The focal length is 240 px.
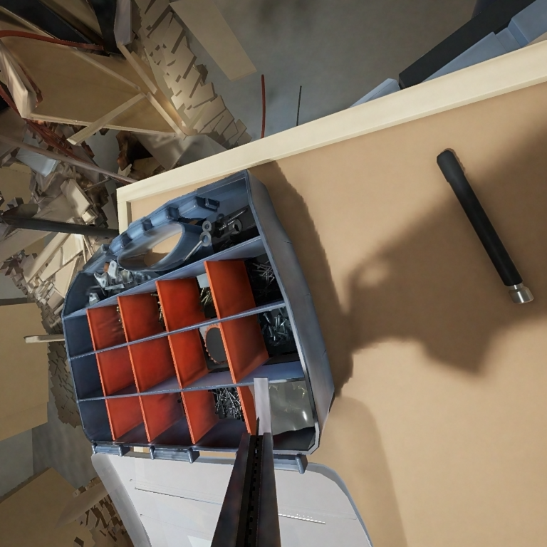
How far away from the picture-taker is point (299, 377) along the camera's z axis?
0.507 ft

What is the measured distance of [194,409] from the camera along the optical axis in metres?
0.205

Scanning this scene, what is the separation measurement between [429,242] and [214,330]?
0.611ft

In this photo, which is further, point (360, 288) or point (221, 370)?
point (221, 370)

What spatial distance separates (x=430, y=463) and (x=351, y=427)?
5.5 centimetres

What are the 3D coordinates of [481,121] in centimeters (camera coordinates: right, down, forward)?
(13.1, -9.6, 15.0)

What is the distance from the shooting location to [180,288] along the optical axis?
8.99 inches

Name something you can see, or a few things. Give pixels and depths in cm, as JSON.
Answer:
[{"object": "black rod", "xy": [446, 157], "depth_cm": 15.1}, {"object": "organizer box", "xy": [146, 500], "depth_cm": 27.3}, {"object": "long black bar", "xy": [58, 226], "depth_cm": 66.7}, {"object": "red hose", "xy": [72, 44], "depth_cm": 74.7}]

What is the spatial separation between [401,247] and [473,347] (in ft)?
0.260

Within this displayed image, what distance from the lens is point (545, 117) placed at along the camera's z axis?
0.448 feet

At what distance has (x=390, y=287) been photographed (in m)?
0.177

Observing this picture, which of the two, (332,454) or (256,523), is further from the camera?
(332,454)

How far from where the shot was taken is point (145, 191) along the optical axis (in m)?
0.291

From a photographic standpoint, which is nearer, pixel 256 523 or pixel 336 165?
pixel 256 523

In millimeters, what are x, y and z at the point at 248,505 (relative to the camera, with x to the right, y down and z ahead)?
(-10, 94, 97)

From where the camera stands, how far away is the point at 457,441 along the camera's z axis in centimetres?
16.2

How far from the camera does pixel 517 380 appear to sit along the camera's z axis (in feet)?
0.482

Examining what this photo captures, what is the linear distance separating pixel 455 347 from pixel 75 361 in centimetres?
38.2
